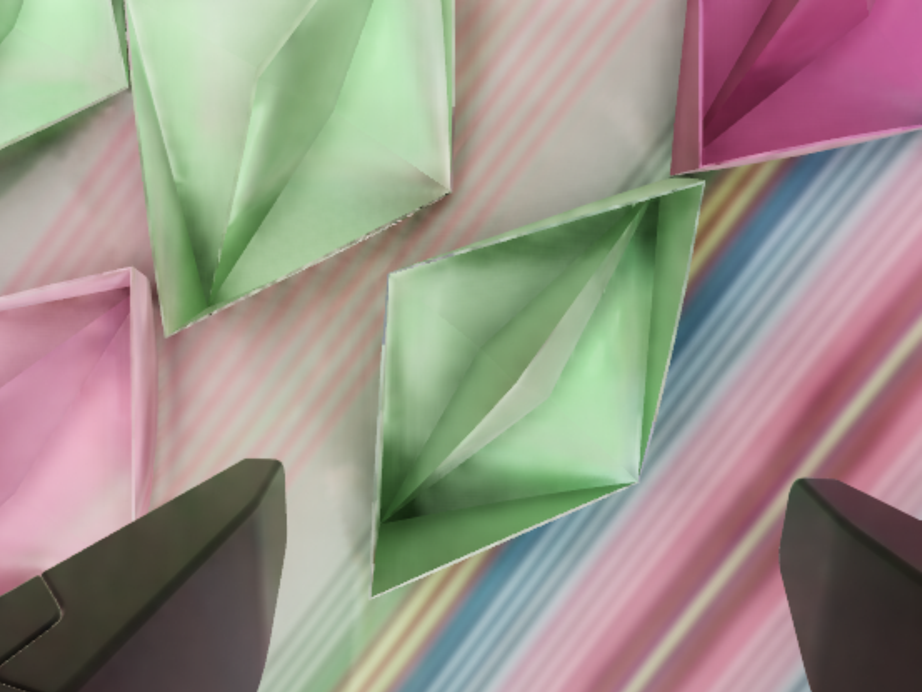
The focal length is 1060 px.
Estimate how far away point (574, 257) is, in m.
0.15
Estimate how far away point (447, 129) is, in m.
0.15
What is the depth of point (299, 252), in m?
0.15
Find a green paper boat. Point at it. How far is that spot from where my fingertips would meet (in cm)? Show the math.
Where the fingertips would meet: at (530, 516), depth ≈ 11.2 cm
Green paper boat: at (474, 346), depth ≈ 15.0 cm
Ahead = object depth − fingertip depth = 15.0 − 11.2 = 3.8 cm
Right of the fingertips ≈ -0.3 cm
Down from the fingertips ≈ -2.0 cm
Distance = √(ahead² + right² + down²) = √(3.8² + (-0.3)² + (-2.0)²) = 4.3 cm
